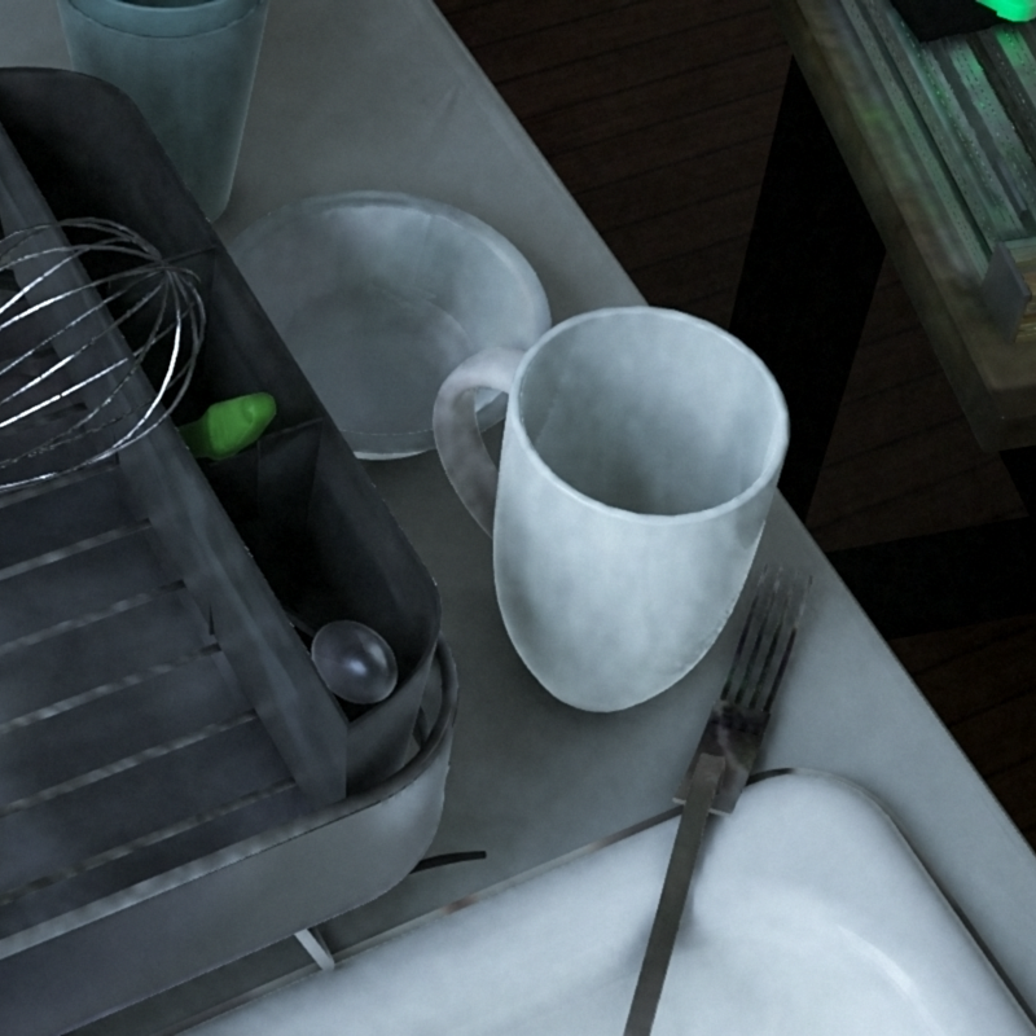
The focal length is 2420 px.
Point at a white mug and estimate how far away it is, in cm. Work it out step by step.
Pixel: (654, 560)
Opposite edges: (569, 318), (701, 658)
Apparent size = sqrt((701 - 569)^2 + (658 - 318)^2) = 365 px
Actual size: about 13.1 cm
Depth = focal length * actual size / apparent size = 2420 * 13.1 / 365 = 86.9 cm
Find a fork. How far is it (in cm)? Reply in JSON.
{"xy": [727, 740], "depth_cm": 90.9}
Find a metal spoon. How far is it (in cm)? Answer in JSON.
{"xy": [343, 668], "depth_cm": 70.5}
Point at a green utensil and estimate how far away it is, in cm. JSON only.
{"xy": [229, 417], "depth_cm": 75.4}
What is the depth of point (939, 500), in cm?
217.6
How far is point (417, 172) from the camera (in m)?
1.078
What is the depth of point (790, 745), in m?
0.917
